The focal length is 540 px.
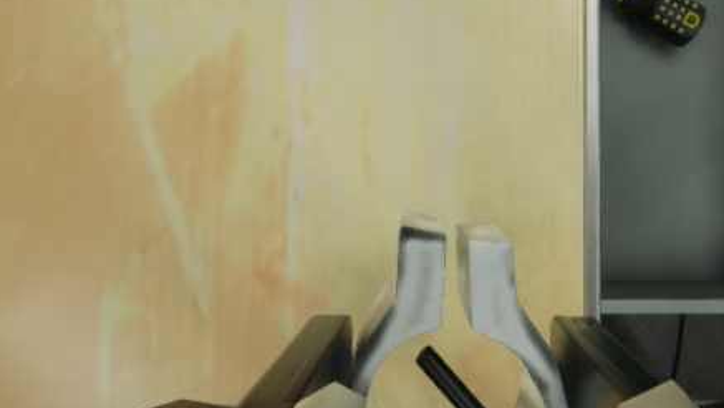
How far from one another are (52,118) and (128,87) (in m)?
0.020

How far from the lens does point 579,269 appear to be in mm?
130

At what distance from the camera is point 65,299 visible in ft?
0.485

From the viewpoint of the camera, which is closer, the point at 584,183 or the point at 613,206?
the point at 584,183

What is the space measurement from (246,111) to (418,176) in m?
0.045

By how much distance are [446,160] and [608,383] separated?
7.9 centimetres

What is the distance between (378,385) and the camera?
139mm

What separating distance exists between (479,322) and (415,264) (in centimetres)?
1.2

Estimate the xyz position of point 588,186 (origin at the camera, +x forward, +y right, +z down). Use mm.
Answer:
(185, 82, -6)

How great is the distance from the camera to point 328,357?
0.073m

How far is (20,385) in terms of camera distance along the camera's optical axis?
0.151 meters

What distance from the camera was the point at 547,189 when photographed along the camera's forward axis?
0.129 meters

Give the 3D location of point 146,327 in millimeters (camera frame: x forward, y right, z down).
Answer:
(146, -52, 30)

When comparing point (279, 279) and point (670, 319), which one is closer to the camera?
point (279, 279)

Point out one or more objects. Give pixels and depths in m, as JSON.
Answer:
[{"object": "yellow black screwdriver", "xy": [658, 15], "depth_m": 0.347}]

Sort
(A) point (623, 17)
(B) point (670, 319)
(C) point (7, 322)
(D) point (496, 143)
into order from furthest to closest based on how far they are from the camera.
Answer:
(B) point (670, 319) > (A) point (623, 17) > (C) point (7, 322) > (D) point (496, 143)

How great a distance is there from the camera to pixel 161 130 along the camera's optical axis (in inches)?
5.54

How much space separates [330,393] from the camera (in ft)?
0.066
